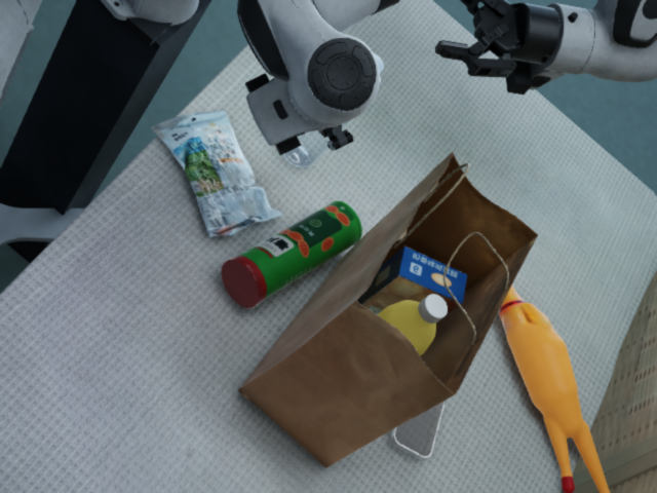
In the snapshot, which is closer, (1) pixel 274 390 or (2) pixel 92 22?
(1) pixel 274 390

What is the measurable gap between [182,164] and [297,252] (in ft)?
0.664

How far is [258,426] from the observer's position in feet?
4.585

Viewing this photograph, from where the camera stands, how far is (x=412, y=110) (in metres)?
1.788

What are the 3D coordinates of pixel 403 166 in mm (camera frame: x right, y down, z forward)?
(116, -123, 1722)

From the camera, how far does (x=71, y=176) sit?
1.919 metres

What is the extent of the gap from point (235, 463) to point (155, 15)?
653mm

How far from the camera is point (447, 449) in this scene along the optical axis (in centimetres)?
151.5

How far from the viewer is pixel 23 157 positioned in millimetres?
1953

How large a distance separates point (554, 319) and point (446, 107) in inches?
15.34

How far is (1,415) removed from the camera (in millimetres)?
1254

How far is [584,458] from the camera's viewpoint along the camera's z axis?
159.4 cm

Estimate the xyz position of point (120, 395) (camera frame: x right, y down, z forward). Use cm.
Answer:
(-24.7, 17.8, 133.1)

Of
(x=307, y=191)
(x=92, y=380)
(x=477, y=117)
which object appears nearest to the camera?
(x=92, y=380)

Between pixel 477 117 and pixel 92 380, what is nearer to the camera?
pixel 92 380

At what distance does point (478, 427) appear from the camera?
155.7 cm

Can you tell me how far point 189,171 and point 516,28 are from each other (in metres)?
0.474
